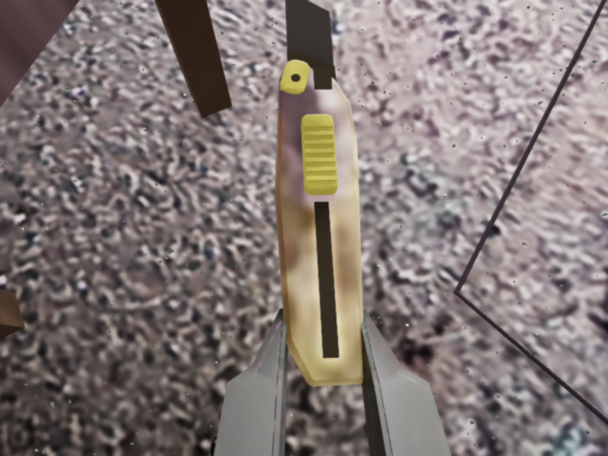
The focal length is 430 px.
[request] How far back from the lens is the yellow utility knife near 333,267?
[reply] 12.2 centimeters.
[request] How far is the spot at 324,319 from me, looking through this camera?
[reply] 11.7 centimeters.
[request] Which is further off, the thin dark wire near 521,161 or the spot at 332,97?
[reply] The thin dark wire near 521,161.
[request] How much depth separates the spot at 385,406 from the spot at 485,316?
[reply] 22.4 centimeters.
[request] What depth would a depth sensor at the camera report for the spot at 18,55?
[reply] 12.8 centimeters.
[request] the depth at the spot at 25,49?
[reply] 13.0 centimeters.
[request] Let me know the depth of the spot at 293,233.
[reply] 12.5 centimeters.
